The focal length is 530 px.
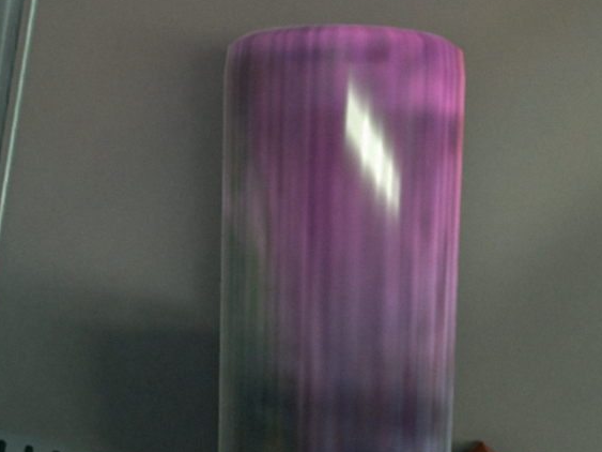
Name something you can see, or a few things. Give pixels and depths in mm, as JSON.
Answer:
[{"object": "drinking bottle", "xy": [311, 137], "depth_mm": 128}]

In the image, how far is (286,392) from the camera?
0.462 feet

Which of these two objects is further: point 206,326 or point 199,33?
point 206,326

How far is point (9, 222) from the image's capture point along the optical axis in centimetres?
20.9

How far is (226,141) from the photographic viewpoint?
150 mm

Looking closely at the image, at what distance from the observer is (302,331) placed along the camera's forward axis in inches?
5.37

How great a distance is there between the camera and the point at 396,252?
0.436ft

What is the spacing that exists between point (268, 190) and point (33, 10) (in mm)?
123

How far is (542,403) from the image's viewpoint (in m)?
0.215

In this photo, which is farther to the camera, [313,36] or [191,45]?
[191,45]

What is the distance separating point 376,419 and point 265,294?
0.043 m

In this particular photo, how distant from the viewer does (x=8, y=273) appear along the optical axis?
0.701 ft

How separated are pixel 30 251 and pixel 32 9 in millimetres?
89

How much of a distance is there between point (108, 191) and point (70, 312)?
0.051m

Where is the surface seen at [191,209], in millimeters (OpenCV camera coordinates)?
(-41, -7, 205)

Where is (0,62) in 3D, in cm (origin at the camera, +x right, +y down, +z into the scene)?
(-10.9, -6.0, 19.7)

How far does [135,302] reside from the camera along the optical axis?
0.214 metres

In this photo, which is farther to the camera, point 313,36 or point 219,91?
point 219,91
